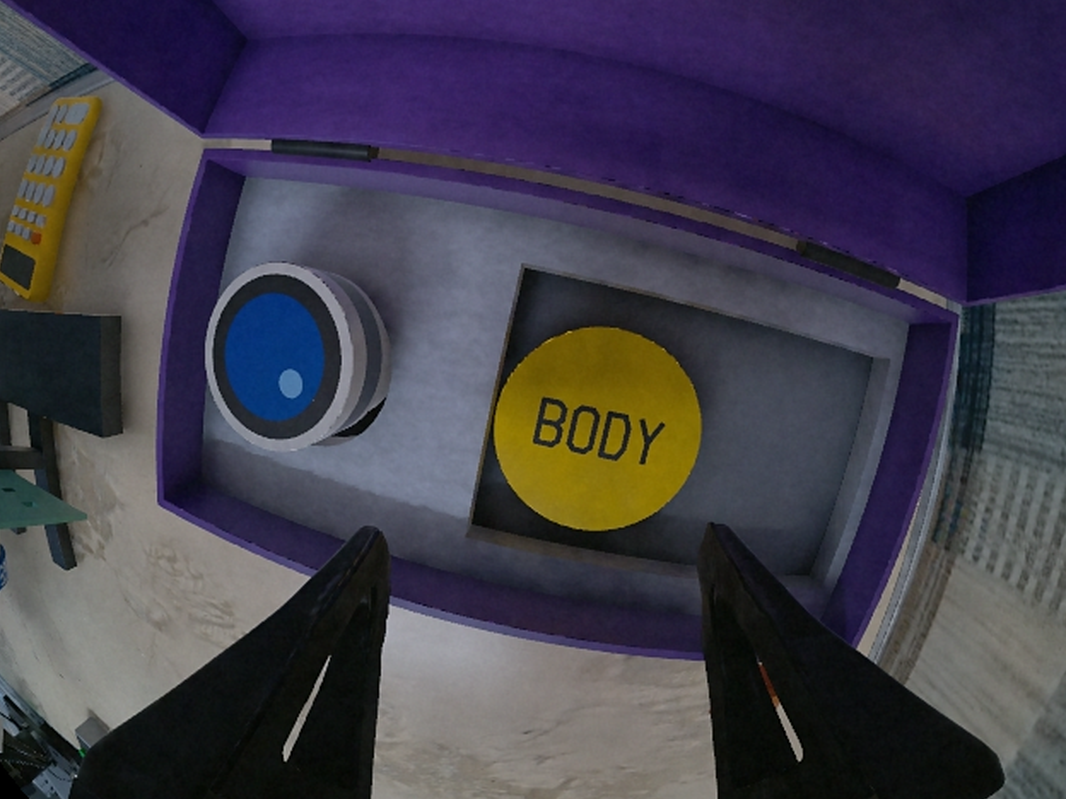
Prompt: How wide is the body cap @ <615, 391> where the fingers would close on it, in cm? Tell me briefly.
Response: From the image, the width of the body cap @ <615, 391> is estimated at 6.4 cm.

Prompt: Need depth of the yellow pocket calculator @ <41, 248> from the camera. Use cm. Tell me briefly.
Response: The z-distance from the camera to the yellow pocket calculator @ <41, 248> is 16.5 cm.

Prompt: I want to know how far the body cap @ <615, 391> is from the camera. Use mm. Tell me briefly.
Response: In this image, the depth of the body cap @ <615, 391> is roughly 141 mm.

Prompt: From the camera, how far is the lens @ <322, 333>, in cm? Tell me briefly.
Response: Seen from the camera, the lens @ <322, 333> lies at a depth of 11.6 cm.

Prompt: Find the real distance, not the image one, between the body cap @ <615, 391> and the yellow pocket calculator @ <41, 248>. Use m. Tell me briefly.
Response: distance from the body cap @ <615, 391> to the yellow pocket calculator @ <41, 248> is roughly 0.356 m

